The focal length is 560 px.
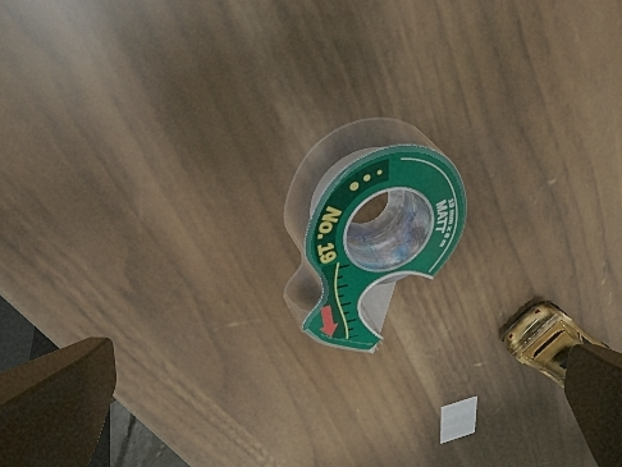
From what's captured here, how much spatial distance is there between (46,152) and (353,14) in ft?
0.32

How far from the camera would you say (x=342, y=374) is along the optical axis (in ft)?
0.80

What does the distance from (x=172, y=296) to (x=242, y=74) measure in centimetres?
8.1

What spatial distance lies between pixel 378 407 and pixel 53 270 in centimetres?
15.7

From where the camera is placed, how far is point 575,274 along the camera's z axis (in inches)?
9.98

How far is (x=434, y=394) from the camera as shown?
0.27m

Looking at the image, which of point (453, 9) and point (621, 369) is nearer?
point (621, 369)

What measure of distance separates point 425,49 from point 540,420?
0.723ft

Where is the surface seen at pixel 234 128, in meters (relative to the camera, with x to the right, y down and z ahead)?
(-0.023, -0.032, 0.174)

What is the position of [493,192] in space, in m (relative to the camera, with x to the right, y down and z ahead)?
(0.068, -0.015, 0.216)

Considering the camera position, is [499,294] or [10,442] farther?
[499,294]

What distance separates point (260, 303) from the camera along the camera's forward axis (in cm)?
21.1

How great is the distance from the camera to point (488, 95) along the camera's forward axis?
0.20m

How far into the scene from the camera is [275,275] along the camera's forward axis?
20.6 cm

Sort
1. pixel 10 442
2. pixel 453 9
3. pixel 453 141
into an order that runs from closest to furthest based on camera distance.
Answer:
pixel 10 442 → pixel 453 9 → pixel 453 141

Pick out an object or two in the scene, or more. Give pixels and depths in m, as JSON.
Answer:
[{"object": "green tape dispenser", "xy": [338, 261], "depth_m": 0.182}]

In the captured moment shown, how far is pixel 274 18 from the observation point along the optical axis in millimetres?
161

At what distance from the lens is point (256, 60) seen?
0.17m
